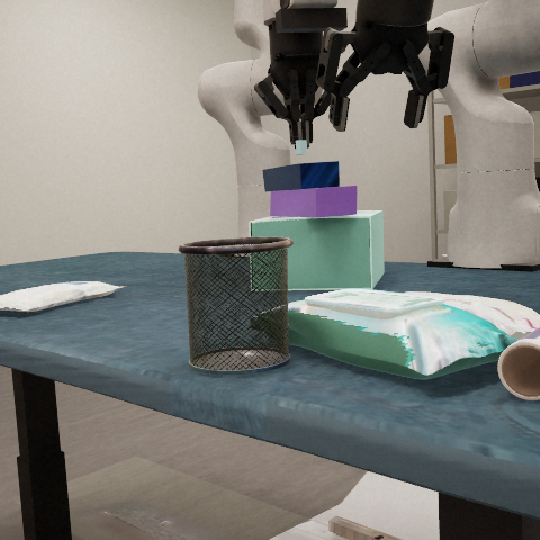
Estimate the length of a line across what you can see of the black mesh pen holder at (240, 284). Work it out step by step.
Physical span ≈ 7.8 cm
Edge pixels: (188, 309), (287, 302)
Span in the image = √((287 − 188)² + (309 − 302)²) = 99 px
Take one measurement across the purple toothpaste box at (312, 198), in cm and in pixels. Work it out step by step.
Physical span ≈ 3.7 cm
Edge pixels: (312, 188), (314, 216)
Span in the image = √((314 − 312)² + (216 − 188)²) = 28 px
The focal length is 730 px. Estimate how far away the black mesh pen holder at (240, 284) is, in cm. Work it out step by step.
Distance from the camera = focal length × physical span / span in the image = 730 × 7.8 / 99 = 57.5 cm
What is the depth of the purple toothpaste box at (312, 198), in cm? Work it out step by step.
Distance from the camera = focal length × physical span / span in the image = 730 × 3.7 / 28 = 96.5 cm
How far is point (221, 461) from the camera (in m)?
2.36
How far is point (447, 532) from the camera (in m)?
1.16
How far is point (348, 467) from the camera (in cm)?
225.0
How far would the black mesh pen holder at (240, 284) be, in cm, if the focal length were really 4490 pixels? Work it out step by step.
Distance from the camera = focal length × physical span / span in the image = 4490 × 7.8 / 99 = 353.8 cm
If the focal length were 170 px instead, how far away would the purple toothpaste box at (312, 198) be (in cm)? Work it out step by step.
Distance from the camera = focal length × physical span / span in the image = 170 × 3.7 / 28 = 22.5 cm
